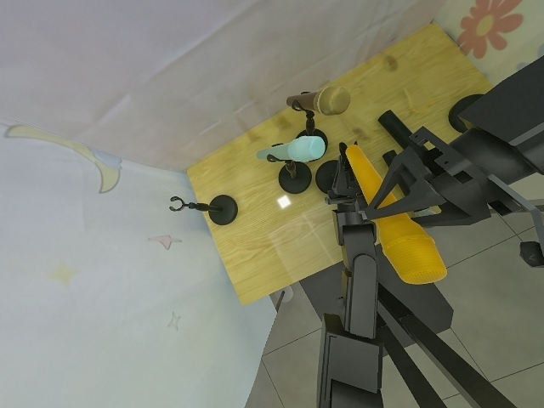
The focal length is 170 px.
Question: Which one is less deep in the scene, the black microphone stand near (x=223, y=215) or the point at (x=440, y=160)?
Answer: point at (x=440, y=160)

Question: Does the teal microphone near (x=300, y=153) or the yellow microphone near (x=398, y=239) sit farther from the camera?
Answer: teal microphone

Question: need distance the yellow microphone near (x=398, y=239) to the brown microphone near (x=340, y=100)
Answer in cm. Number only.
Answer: 21.7

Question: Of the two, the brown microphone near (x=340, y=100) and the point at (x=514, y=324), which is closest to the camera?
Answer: brown microphone near (x=340, y=100)

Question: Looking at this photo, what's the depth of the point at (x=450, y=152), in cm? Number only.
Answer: 13.4

